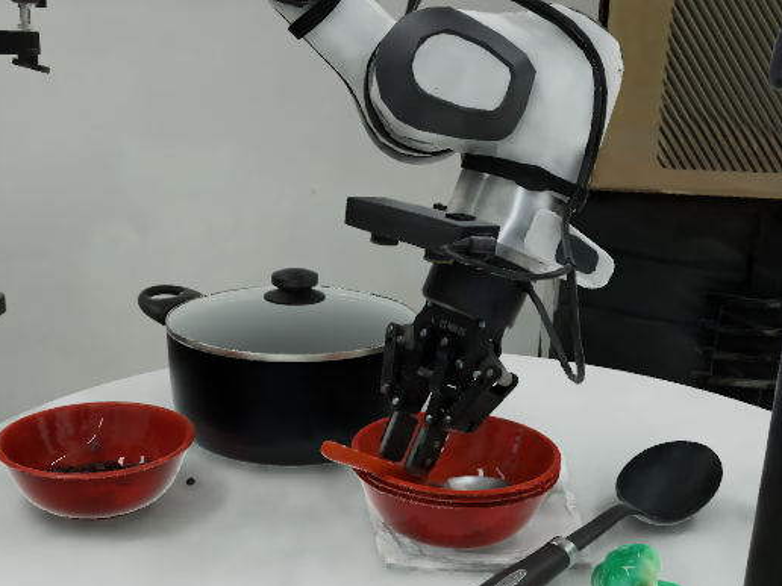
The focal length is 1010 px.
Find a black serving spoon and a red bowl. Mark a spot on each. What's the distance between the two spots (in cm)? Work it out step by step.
Black serving spoon: pixel (687, 479), depth ≈ 86.1 cm
Red bowl: pixel (84, 426), depth ≈ 90.7 cm
Gap in the image plane ≈ 52.5 cm
Depth gap = 90.7 - 86.1 = 4.6 cm
Distance = sqrt(gap in the image plane^2 + depth gap^2) = sqrt(52.5^2 + 4.6^2) = 52.7 cm
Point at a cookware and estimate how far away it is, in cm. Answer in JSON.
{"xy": [287, 326], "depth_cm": 91.3}
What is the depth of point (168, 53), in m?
2.035
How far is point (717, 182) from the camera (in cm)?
116.3
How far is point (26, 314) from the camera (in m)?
2.289
